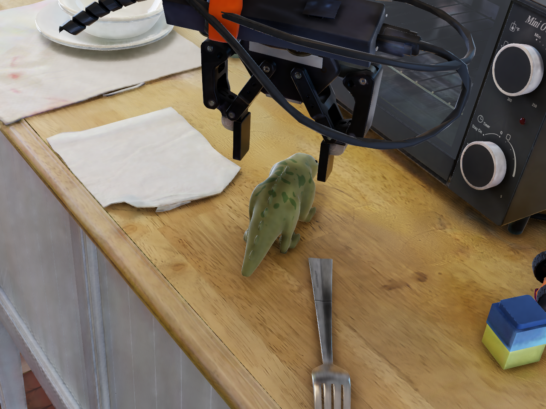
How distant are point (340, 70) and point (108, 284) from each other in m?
0.367

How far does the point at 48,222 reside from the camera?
942 millimetres

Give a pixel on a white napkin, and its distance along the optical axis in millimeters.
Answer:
(164, 174), 766 millimeters

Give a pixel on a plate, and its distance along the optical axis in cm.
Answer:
[126, 47], 95.6 cm

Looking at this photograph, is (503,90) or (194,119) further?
(194,119)

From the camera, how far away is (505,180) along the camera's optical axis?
26.91 inches

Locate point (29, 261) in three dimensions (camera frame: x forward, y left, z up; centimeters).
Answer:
(107.7, 32.9, -7.7)

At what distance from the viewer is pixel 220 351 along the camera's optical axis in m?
0.589

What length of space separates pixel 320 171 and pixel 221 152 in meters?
0.185

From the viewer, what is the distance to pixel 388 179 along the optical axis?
79.0 centimetres

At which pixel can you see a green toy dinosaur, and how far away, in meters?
(285, 205), 0.660 meters

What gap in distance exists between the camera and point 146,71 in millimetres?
940

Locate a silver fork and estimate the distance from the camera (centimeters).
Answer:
[321,270], 66.5 centimeters

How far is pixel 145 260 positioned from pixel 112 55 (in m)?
0.392

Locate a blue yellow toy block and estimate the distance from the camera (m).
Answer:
(523,318), 0.570 m

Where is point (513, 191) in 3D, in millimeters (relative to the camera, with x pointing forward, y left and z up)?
(678, -204, 11)

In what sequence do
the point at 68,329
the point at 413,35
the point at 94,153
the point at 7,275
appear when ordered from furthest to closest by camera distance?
the point at 7,275 → the point at 68,329 → the point at 94,153 → the point at 413,35

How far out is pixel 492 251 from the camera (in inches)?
27.77

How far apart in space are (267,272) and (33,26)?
0.555 meters

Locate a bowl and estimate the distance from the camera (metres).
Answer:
(129, 28), 0.976 metres

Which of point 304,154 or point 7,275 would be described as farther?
point 7,275

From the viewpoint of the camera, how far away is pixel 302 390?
559 mm

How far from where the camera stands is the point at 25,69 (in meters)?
0.923
